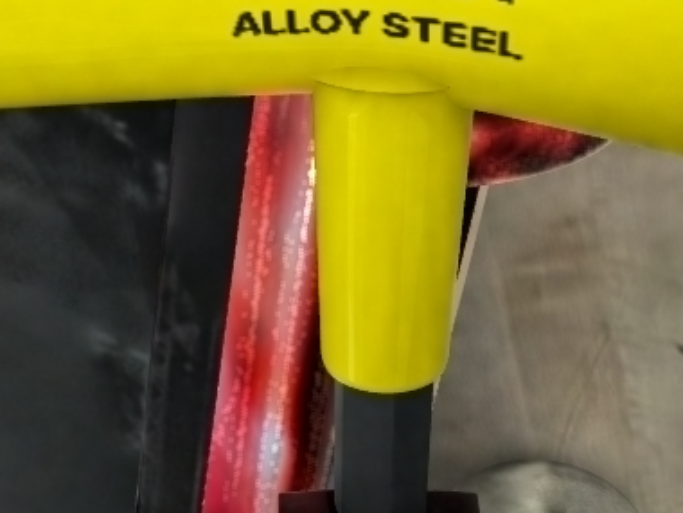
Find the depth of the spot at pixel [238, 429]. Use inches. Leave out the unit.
7.5

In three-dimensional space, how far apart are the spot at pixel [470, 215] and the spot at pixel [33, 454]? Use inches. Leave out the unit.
8.8

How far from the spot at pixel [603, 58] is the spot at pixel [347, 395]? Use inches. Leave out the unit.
1.8

